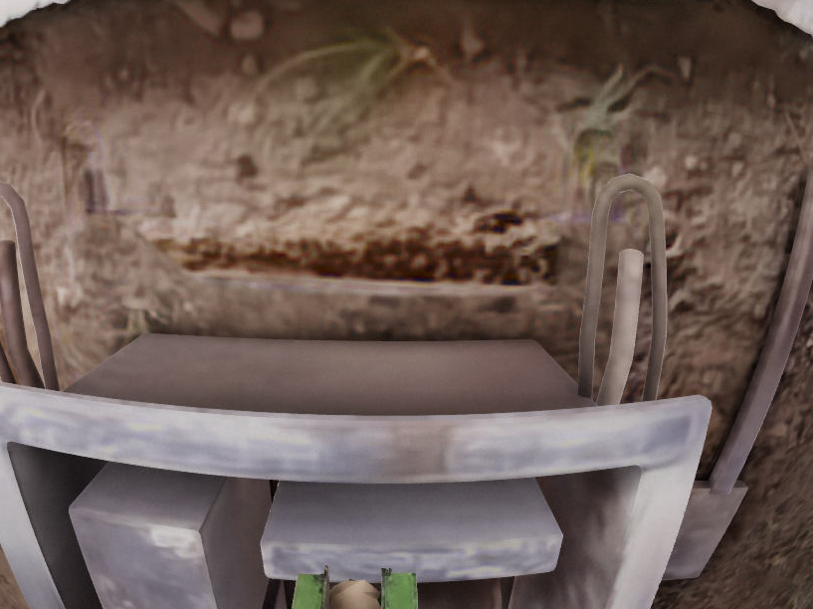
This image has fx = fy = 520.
> sideways move needed to align with the grey metal mold at (150,521) in inches? Use a full sentence.
I need to move sideways to line up with the grey metal mold at (150,521), and the move is 2.5 inches left.
> What is the remaining forward travel for the fingers to reach the grey metal mold at (150,521) in inches? Use a full sentence.
The axial distance from the jaws to the grey metal mold at (150,521) is 1.1 inches.
